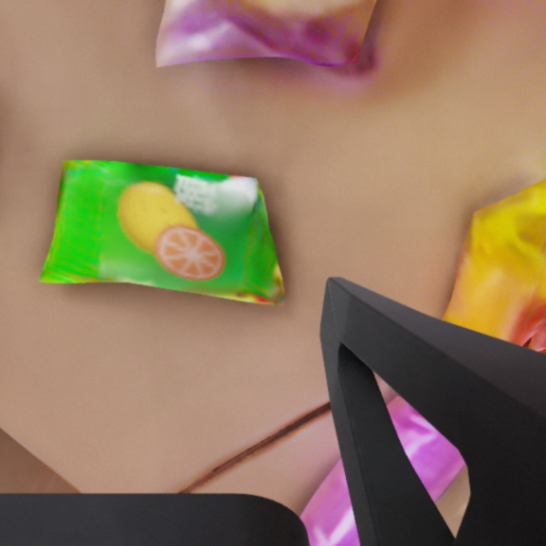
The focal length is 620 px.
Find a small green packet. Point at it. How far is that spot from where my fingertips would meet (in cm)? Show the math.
Where the fingertips would meet: at (157, 304), depth ~ 12.7 cm
Small green packet: at (195, 219), depth ~ 15.8 cm
Ahead = object depth - fingertip depth = 15.8 - 12.7 = 3.1 cm
Right of the fingertips ~ 0.8 cm
Down from the fingertips ~ -2.0 cm
Distance = sqrt(ahead**2 + right**2 + down**2) = sqrt(3.1**2 + 0.8**2 + (-2.0)**2) = 3.8 cm
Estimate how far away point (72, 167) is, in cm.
16.3
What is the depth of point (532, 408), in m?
0.056
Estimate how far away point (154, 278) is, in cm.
16.7
